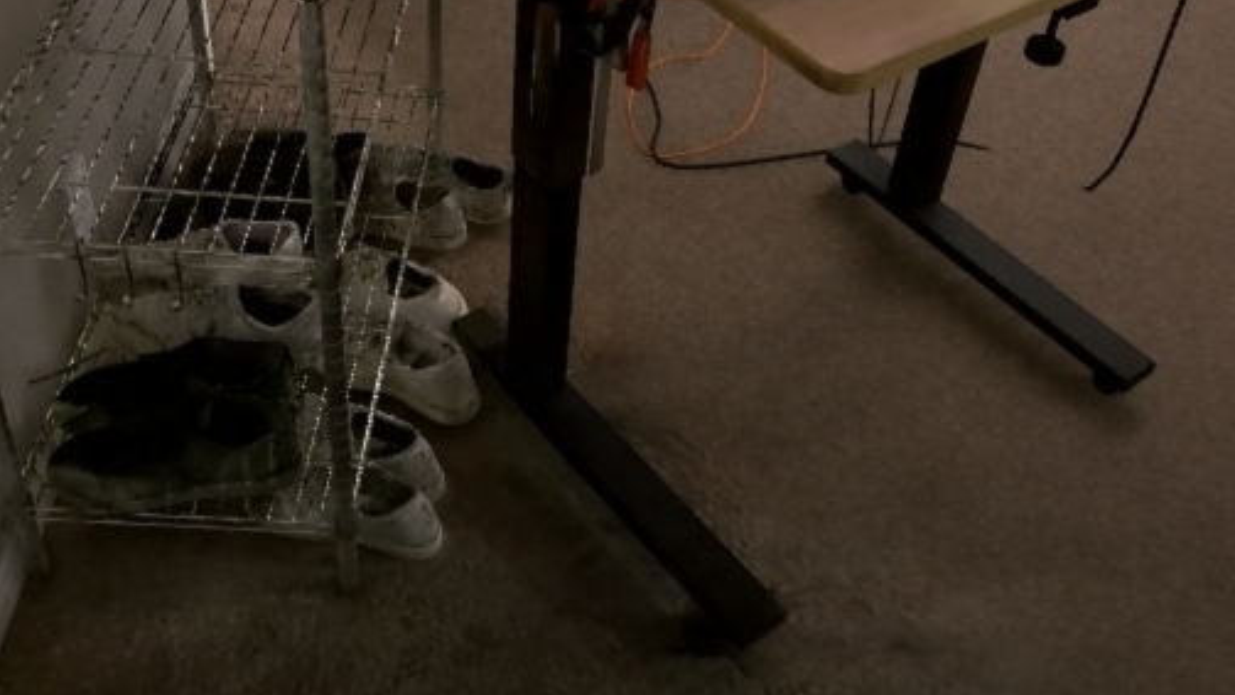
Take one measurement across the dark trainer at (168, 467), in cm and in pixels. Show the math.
Physical span ≈ 11.2 cm
Endpoints: (162, 412), (173, 503)
Span in pixels = √((173 − 162)² + (503 − 412)²) = 92 px
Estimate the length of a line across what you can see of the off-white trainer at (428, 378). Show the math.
Physical span ≈ 11.2 cm
Endpoints: (414, 407), (449, 338)
Span in pixels = √((449 − 414)² + (407 − 338)²) = 77 px
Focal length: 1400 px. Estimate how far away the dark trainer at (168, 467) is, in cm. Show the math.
Distance from the camera = focal length × physical span ÷ span in pixels = 1400 × 11.2 ÷ 92 = 170.4 cm
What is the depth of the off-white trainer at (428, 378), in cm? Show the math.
Distance from the camera = focal length × physical span ÷ span in pixels = 1400 × 11.2 ÷ 77 = 203.6 cm
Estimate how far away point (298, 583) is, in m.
1.791
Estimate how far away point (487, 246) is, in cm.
231.0
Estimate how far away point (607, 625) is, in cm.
179.4
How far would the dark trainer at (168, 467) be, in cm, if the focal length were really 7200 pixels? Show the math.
Distance from the camera = focal length × physical span ÷ span in pixels = 7200 × 11.2 ÷ 92 = 876.5 cm
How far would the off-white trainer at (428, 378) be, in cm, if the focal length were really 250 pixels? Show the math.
Distance from the camera = focal length × physical span ÷ span in pixels = 250 × 11.2 ÷ 77 = 36.4 cm
